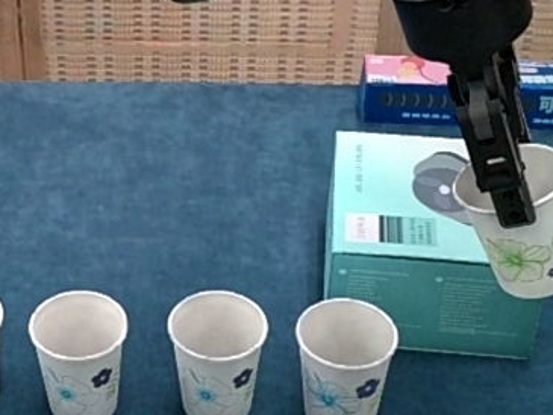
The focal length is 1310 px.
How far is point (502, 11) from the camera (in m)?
0.742
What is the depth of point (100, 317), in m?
0.990
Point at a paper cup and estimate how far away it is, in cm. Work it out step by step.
Pixel: (332, 340)
Endpoints: (300, 353), (384, 379)
Span in the image = √((384 − 300)² + (379 − 353)²) = 88 px
True span ≈ 6.2 cm
Distance = focal length × true span ÷ span in the image = 1310 × 6.2 ÷ 88 = 92.3 cm
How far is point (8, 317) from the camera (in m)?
1.090
